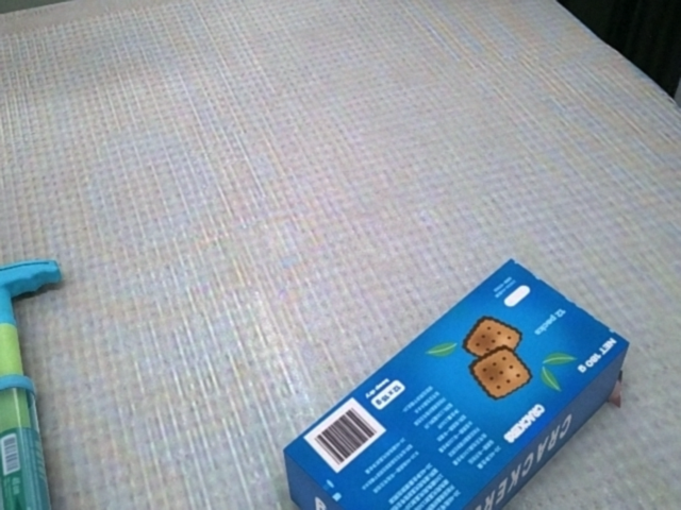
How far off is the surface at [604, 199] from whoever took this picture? It's roughly 69.6 cm from the lens.
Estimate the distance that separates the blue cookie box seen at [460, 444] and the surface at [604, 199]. Estimated: 31.5 cm.
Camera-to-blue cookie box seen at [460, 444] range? Close to 46.9 cm.
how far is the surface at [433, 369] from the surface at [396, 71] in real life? About 42.1 cm.
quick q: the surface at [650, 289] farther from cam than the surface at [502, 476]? yep
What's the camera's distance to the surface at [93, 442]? Roughly 54.3 cm from the viewpoint.
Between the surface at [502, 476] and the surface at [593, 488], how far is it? Roughly 8.0 cm.
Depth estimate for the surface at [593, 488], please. It's about 50.9 cm away.
